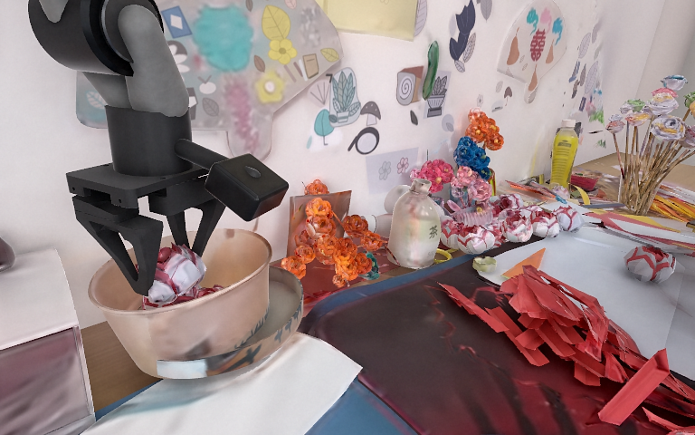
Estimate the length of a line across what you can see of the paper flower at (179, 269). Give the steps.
Real span ≈ 5.3 cm
Opposite edges: (169, 303), (186, 246)
Apparent span = sqrt((186 - 169)^2 + (303 - 246)^2) = 59 px
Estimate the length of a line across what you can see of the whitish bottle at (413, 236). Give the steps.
Real span ≈ 13.0 cm
Opposite edges: (409, 268), (423, 179)
Apparent span = sqrt((423 - 409)^2 + (268 - 179)^2) = 90 px
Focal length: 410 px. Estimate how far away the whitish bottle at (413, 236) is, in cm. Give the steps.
Distance = focal length * real span / apparent span = 410 * 13.0 / 90 = 59.2 cm
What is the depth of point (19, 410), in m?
0.278
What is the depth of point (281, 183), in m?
0.288
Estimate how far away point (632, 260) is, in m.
0.565
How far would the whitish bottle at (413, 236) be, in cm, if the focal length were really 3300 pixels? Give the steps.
Distance = focal length * real span / apparent span = 3300 * 13.0 / 90 = 476.7 cm
